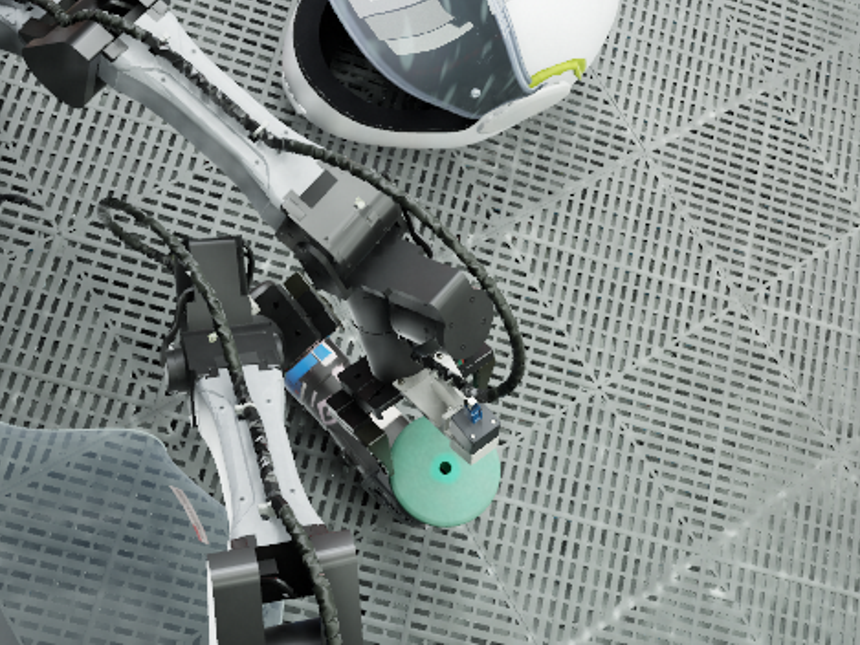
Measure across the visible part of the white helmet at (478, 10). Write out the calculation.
Physical size ≈ 33.0 cm
Opposite edges: (293, 10), (616, 10)
Size in pixels = 616 - 293 = 323 px
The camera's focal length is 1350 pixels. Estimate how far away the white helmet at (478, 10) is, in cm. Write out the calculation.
Depth = focal length × physical size / size in pixels = 1350 × 33.0 / 323 = 137.9 cm
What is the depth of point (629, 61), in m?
1.569
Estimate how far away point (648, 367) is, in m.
1.439
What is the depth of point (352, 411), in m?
1.126
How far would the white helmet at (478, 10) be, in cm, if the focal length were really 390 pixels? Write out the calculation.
Depth = focal length × physical size / size in pixels = 390 × 33.0 / 323 = 39.8 cm
